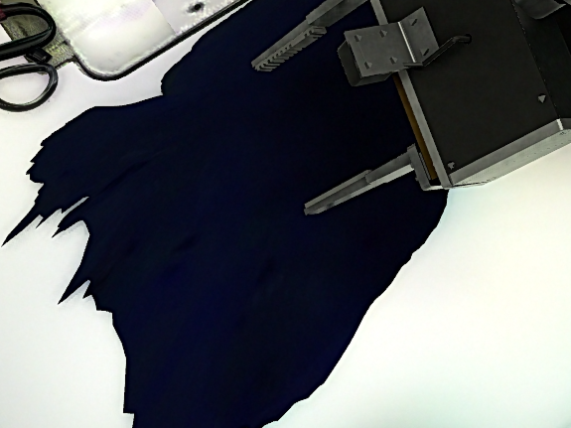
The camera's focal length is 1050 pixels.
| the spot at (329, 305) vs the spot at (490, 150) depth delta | 180 mm. |
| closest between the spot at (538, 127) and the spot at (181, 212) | The spot at (538, 127). |
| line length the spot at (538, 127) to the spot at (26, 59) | 392 mm. |
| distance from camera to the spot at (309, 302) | 723 mm. |
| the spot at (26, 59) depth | 753 mm. |
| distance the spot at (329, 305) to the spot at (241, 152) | 123 mm. |
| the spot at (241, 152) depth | 741 mm. |
